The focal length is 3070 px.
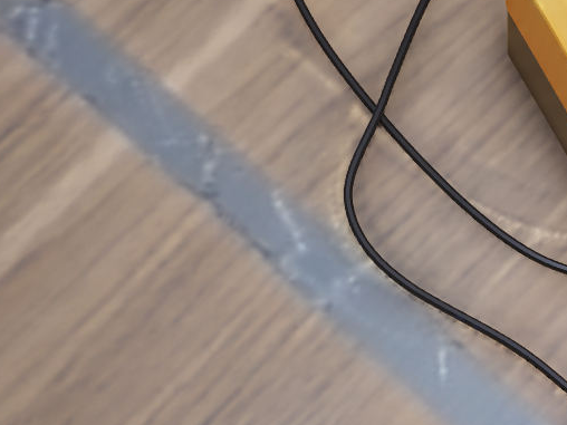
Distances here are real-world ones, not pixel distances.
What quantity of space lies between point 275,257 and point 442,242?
0.047 metres

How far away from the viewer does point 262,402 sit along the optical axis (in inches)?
33.50

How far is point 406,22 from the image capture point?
89.1cm

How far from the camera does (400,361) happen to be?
0.853m

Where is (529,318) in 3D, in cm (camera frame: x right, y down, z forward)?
(6.9, 3.0, 85.5)

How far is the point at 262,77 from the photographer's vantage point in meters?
0.887

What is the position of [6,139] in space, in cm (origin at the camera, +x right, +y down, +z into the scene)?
(-7.9, -2.1, 88.4)

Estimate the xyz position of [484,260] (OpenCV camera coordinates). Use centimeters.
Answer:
(5.7, 1.3, 86.3)

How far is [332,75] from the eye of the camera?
0.886m

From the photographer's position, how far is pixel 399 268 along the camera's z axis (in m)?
0.863

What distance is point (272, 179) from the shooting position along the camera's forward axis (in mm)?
875

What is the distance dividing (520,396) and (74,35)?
170 mm

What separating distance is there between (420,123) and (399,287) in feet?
0.165

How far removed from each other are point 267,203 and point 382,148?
3.7 cm

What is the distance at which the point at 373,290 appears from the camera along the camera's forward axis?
33.90 inches

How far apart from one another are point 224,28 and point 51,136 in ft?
0.195

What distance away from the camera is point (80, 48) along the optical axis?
0.894 metres
